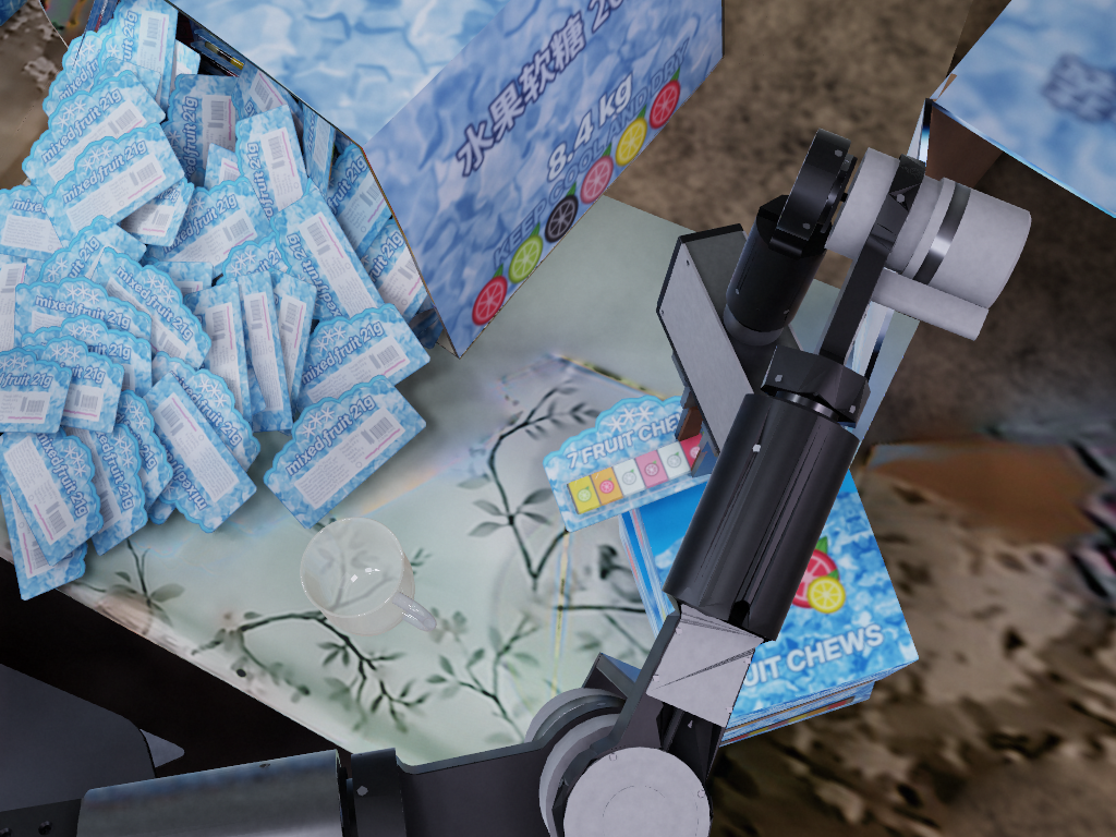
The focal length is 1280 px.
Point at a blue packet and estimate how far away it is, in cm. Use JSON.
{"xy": [628, 451], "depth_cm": 94.5}
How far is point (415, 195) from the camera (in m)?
1.015
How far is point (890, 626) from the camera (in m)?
0.913
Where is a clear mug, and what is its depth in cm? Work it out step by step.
Location: (372, 573)
Opposite edges: (332, 522), (382, 633)
Apparent span = √((382 - 332)² + (633 - 522)²) = 122 px
Actual span ≈ 10.3 cm
Distance = focal length · actual span / apparent span = 1280 · 10.3 / 122 = 108.1 cm
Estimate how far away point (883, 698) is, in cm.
107.0
